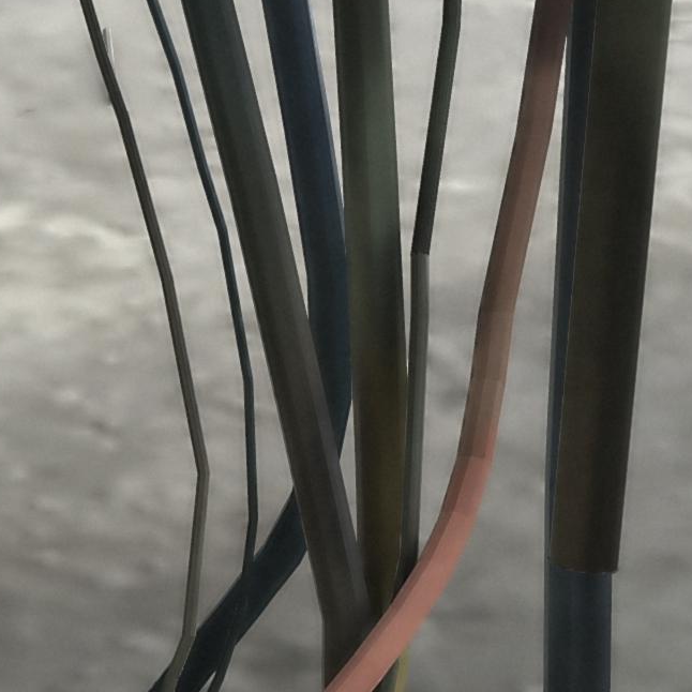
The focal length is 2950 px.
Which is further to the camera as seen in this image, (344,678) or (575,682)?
(575,682)

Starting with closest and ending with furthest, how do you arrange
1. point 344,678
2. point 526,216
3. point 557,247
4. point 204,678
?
point 344,678 → point 526,216 → point 557,247 → point 204,678

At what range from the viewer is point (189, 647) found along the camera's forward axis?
0.328 metres

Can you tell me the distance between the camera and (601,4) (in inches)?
13.79

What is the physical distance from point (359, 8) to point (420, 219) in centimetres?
2.6

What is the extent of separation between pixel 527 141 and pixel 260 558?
9.4cm

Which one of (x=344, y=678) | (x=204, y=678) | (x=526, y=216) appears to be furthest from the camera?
(x=204, y=678)

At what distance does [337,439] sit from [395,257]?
59 millimetres

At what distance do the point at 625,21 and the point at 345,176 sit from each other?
0.127ft

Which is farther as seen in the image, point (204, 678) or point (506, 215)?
point (204, 678)

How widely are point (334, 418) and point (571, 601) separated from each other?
0.138 ft

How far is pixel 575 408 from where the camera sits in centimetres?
37.1

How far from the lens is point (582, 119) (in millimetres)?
386

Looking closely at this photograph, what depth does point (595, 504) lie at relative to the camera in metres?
0.375

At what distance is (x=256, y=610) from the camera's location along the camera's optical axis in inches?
16.76

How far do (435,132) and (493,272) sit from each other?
0.019 metres

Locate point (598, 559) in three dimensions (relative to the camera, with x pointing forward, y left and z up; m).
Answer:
(0.379, -0.032, -0.027)

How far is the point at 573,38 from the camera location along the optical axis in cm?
38.2

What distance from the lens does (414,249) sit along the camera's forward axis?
35.5 cm

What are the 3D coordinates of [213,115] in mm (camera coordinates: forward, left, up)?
(345, 15, 27)

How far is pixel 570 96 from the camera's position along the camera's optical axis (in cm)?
38.6

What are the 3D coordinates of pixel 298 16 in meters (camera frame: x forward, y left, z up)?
(0.373, 0.006, 0.042)

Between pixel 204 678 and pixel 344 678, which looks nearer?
pixel 344 678
